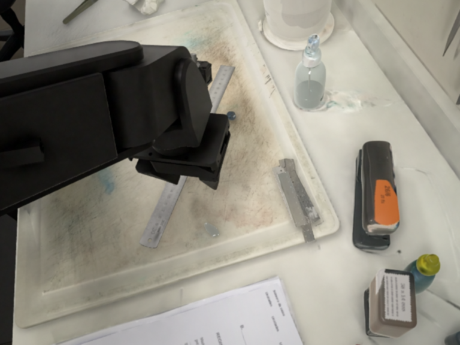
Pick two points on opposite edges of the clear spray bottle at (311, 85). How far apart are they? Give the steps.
Actual span ≈ 4.3 cm
Opposite edges: (294, 85), (325, 85)
Apparent span = 325 - 294 = 31 px
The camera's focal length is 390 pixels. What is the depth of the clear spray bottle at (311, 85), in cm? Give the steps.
Depth = focal length × actual span / apparent span = 390 × 4.3 / 31 = 54.1 cm
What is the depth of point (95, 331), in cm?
44.8
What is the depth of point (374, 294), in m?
0.371
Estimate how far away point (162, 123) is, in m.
0.310
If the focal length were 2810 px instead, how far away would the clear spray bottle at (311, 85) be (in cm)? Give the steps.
Depth = focal length × actual span / apparent span = 2810 × 4.3 / 31 = 389.8 cm
